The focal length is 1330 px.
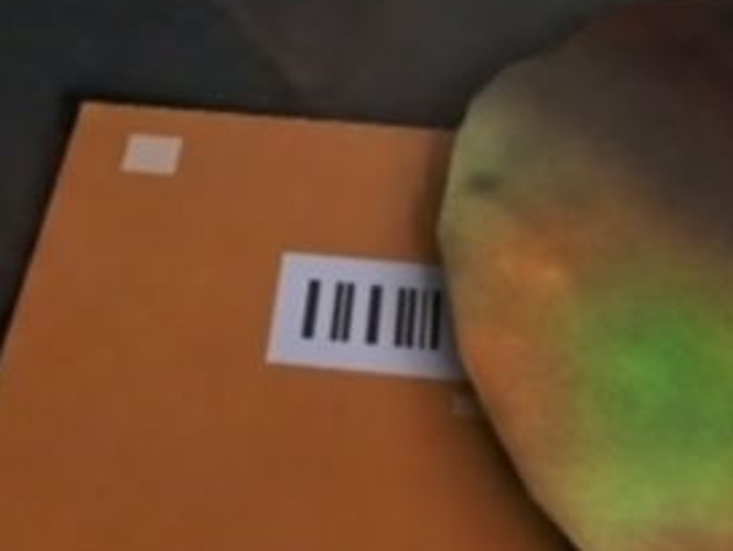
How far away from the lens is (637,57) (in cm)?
34.9

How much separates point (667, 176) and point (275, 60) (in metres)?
0.112

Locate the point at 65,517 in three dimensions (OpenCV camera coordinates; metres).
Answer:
(-0.059, 0.048, 0.259)

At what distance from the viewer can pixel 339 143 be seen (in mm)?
334

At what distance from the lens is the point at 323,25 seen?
1.228ft

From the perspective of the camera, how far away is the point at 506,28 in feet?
1.237

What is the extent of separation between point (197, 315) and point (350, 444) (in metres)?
0.047

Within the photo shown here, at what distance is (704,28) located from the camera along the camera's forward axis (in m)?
0.355

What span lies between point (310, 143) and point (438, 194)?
0.116 feet

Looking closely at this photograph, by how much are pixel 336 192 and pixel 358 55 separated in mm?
60

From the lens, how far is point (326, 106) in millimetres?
352

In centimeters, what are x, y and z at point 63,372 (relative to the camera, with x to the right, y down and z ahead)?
(-6.5, 2.1, 28.2)

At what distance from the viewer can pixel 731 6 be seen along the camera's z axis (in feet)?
1.196

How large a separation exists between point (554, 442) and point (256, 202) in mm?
97

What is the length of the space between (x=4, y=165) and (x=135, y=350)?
0.247ft

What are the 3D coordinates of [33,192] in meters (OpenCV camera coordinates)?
(-0.083, -0.021, 0.326)

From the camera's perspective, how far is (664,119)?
0.326m

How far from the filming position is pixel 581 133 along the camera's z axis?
1.051 ft
